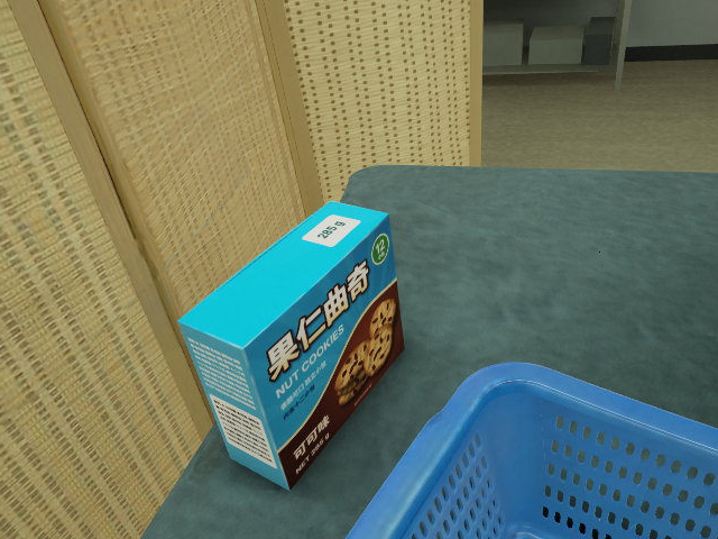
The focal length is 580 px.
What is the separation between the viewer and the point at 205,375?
38.8 cm

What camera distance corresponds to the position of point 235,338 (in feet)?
1.136

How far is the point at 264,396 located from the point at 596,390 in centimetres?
19.5

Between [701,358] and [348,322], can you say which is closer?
[348,322]

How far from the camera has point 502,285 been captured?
57.6 cm

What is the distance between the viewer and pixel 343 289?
1.347 feet

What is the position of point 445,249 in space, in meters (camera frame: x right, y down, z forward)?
(0.096, -0.022, 0.640)

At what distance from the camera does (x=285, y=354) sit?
37.2 cm

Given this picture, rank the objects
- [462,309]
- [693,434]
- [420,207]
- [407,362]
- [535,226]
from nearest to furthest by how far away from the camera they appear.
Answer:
[693,434], [407,362], [462,309], [535,226], [420,207]

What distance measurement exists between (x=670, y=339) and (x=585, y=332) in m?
0.068

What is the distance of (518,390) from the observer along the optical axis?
0.332 metres

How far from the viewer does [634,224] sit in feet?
2.085

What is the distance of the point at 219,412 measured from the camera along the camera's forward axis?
0.409 m

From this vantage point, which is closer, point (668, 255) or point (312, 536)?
point (312, 536)

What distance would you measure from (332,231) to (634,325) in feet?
0.926

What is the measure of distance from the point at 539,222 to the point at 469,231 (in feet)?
0.261

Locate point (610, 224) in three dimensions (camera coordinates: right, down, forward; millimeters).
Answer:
(279, -50, 641)
